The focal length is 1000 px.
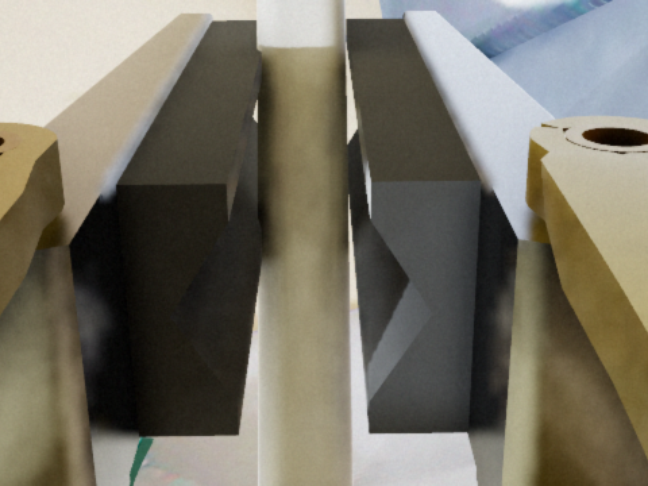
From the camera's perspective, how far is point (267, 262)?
0.106 meters

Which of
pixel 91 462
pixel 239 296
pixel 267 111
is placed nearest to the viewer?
pixel 91 462

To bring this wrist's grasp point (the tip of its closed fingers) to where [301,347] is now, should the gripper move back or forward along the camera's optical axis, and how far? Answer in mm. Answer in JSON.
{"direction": "back", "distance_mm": 28}

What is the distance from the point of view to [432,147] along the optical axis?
0.246 ft

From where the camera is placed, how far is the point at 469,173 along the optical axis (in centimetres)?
6.9

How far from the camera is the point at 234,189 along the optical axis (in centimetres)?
7.4

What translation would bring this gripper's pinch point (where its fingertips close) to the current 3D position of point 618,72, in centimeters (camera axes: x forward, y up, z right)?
(34.6, 6.3, 14.4)

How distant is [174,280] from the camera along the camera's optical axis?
7.0 centimetres

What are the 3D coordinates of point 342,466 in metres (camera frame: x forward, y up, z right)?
(0.103, -0.023, 0.002)

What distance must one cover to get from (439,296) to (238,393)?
0.017 m

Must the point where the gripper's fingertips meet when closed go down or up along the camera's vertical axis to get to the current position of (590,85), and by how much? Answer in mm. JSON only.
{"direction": "up", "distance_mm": 60}

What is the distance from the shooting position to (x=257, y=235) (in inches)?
4.11

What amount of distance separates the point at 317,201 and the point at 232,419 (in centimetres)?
3.7

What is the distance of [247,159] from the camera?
119 mm

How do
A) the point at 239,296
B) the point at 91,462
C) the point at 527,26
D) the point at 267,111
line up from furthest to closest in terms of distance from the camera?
the point at 527,26 > the point at 267,111 > the point at 239,296 > the point at 91,462

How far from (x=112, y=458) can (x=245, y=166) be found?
5.5cm

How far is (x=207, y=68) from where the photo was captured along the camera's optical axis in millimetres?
103

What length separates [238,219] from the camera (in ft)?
0.332

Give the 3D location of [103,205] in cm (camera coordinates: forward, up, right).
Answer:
(6.4, 0.2, -1.4)

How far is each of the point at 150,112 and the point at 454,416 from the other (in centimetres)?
3.5

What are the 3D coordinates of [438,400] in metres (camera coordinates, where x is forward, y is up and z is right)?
(0.074, -0.012, 0.008)

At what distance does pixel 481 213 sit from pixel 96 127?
31 millimetres

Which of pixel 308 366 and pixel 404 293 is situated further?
pixel 308 366

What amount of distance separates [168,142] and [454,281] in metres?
0.025

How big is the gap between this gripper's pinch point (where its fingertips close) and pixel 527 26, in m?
0.399

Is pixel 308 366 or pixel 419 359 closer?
pixel 419 359

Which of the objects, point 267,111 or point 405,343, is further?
point 267,111
